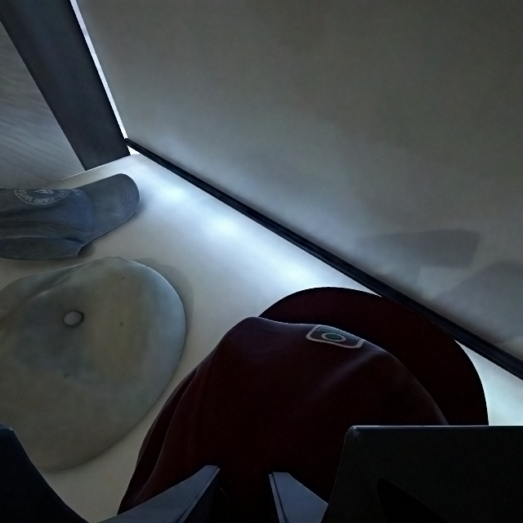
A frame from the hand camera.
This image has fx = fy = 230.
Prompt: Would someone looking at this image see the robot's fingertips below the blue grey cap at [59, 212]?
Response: Yes.

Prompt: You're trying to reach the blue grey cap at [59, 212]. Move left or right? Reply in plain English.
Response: With respect to the fingers, the blue grey cap at [59, 212] is located on the left.

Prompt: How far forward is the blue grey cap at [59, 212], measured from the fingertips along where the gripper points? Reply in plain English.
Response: The blue grey cap at [59, 212] lies ahead of the gripper tips, along the gripper axis, by 11.1 inches.

